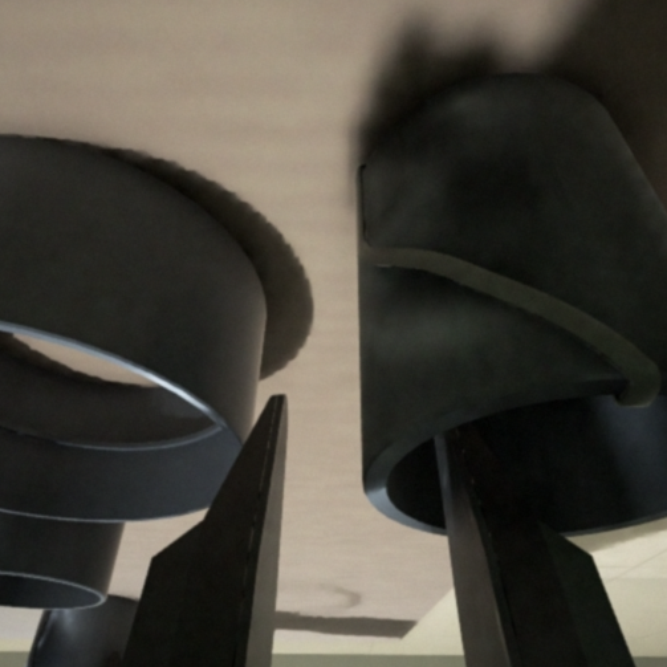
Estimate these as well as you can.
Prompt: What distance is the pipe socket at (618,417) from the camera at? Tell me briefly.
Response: About 0.103 metres.

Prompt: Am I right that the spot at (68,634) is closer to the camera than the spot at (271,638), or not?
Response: no

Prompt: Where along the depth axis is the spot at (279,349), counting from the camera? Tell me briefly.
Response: I'd say 0.172 metres.

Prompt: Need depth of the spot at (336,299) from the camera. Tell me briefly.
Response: That's 0.153 metres.

